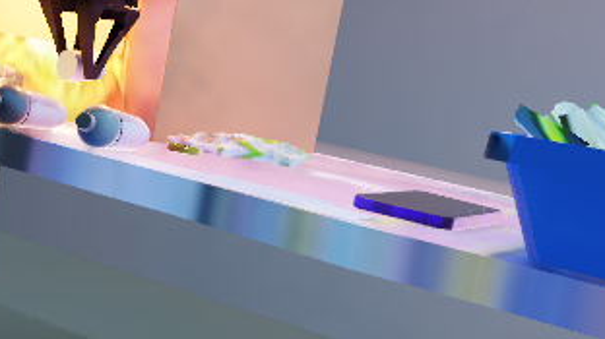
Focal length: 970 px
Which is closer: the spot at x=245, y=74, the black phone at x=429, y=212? the black phone at x=429, y=212
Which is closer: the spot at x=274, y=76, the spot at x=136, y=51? the spot at x=136, y=51
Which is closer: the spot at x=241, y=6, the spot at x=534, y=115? the spot at x=534, y=115
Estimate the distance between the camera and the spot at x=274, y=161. 0.984 metres
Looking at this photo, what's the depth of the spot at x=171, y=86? 0.987 metres
